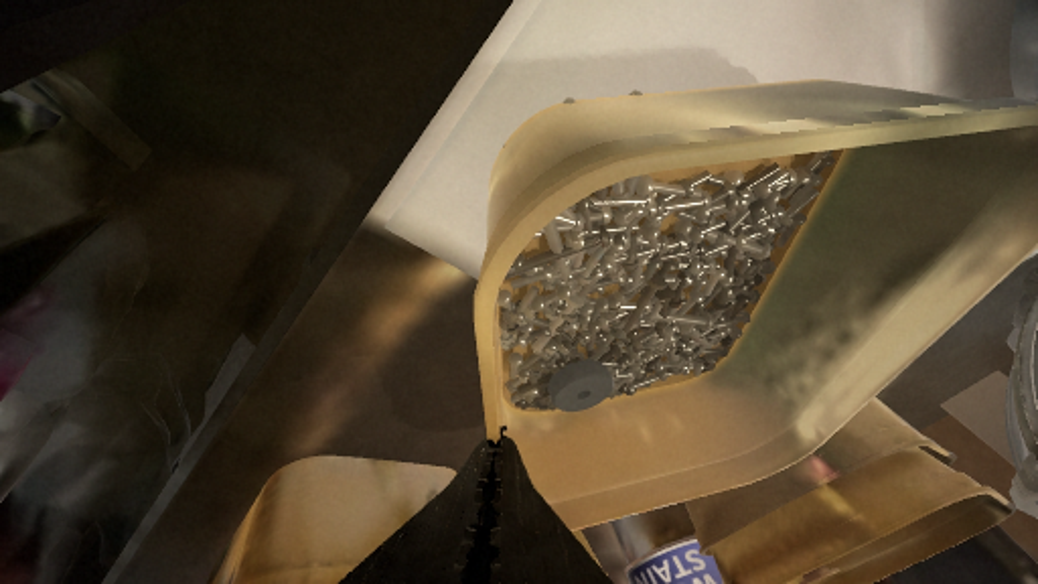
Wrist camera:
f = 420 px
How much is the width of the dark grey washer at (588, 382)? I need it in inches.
around 1.2 inches
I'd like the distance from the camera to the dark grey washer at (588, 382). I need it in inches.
around 7.4 inches
